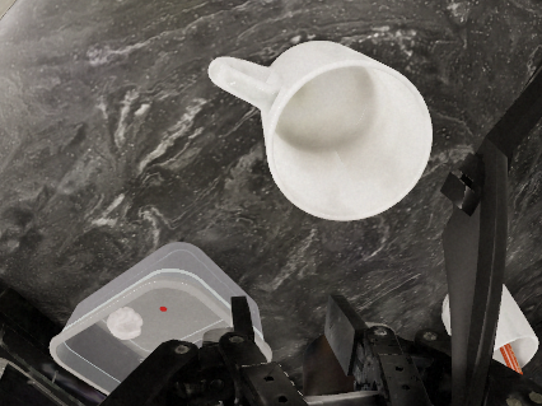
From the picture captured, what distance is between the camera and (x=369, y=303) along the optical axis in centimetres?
34.6

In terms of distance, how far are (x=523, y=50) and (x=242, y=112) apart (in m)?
0.223

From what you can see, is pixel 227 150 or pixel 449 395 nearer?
pixel 449 395

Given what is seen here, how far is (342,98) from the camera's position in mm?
234

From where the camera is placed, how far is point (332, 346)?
0.155m

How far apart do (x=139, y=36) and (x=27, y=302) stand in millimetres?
294

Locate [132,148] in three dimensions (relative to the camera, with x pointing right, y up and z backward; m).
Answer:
(-0.097, 0.040, -0.248)

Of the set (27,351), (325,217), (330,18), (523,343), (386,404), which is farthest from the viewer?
(27,351)

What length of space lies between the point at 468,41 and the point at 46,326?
462mm

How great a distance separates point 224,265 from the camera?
0.309m

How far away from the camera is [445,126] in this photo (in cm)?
25.5

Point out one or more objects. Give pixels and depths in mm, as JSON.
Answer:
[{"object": "white crumpled scrap", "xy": [118, 325], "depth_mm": 315}, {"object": "white mug", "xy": [339, 167], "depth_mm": 226}]

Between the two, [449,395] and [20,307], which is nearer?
[449,395]

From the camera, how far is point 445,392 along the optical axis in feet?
0.376

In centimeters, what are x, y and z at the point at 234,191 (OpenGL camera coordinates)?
(-2.7, 0.8, -27.3)

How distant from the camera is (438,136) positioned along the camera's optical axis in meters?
0.259

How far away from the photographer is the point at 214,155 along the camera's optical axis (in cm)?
25.7

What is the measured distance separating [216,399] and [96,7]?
9.01 inches
